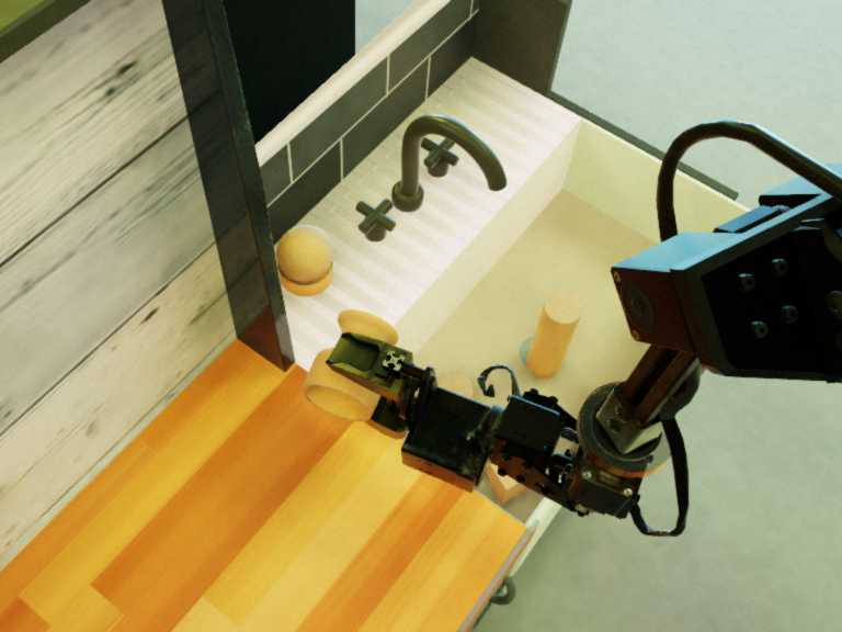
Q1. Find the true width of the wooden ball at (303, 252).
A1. Around 41 mm.

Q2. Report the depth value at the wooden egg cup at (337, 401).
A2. Around 601 mm.

